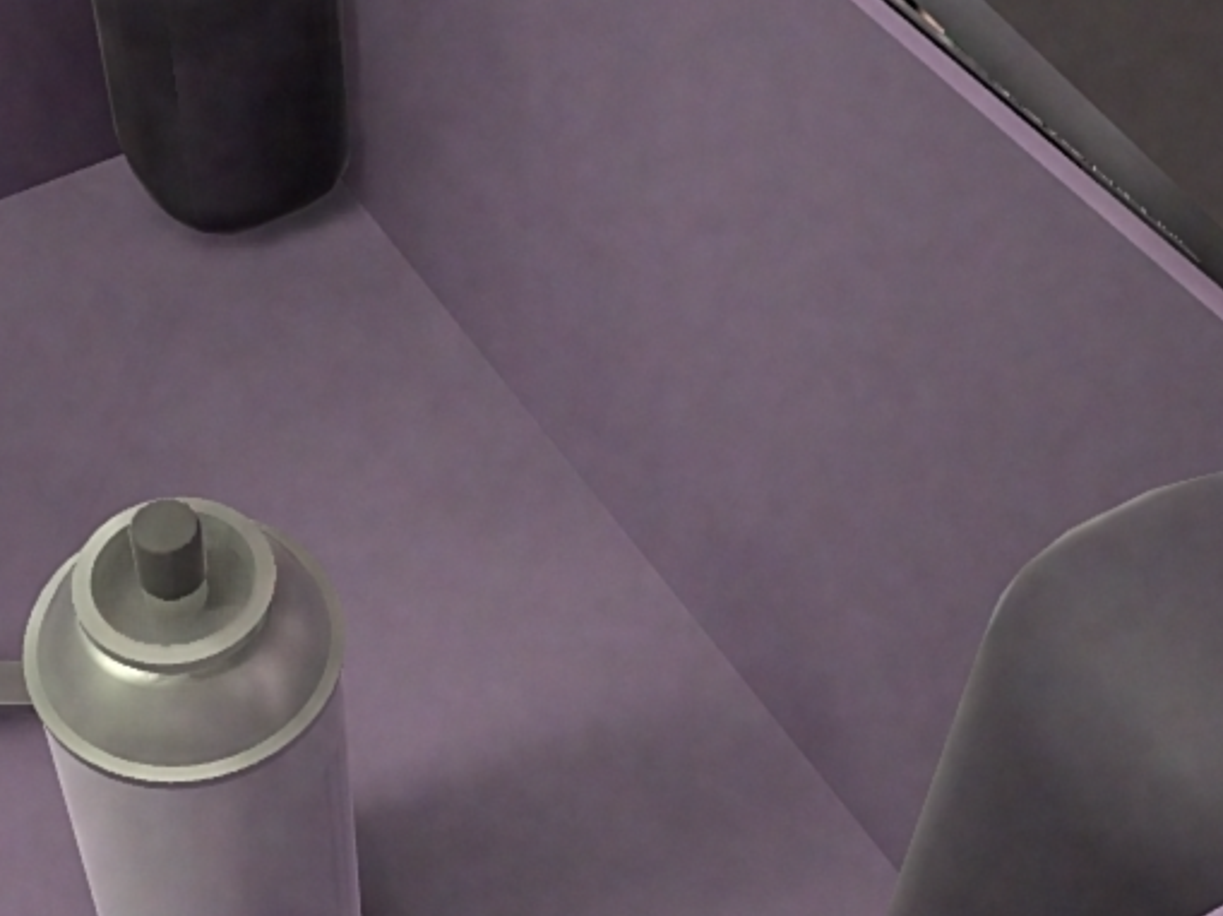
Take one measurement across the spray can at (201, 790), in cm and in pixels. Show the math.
True span ≈ 4.9 cm
Endpoints: (65, 800), (350, 781)
Apparent span = √((350 - 65)² + (800 - 781)²) = 286 px
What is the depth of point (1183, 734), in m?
0.237
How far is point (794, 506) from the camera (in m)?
0.406
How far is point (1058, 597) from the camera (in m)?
0.253
